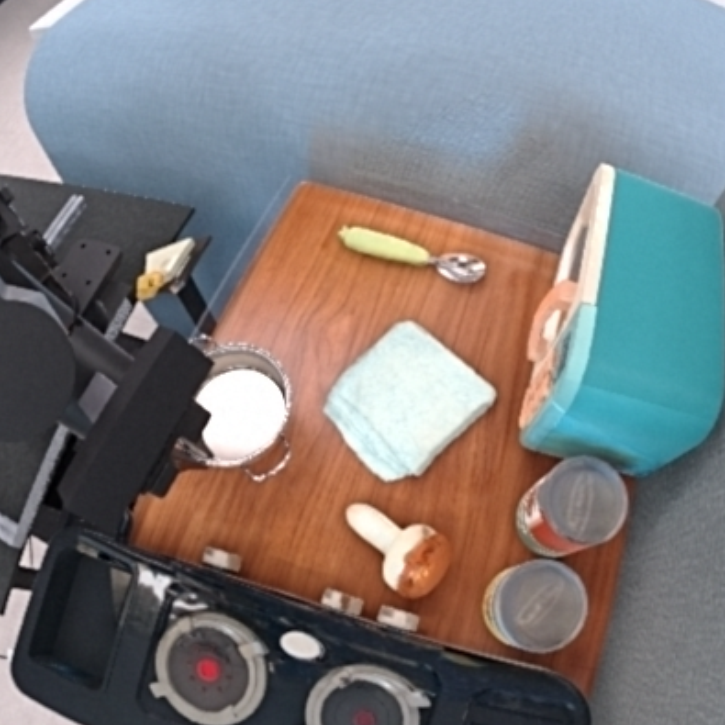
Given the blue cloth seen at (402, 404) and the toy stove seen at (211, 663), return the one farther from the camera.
The blue cloth.
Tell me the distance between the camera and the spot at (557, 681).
305mm.
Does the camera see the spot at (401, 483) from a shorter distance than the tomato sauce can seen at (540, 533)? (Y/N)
N.
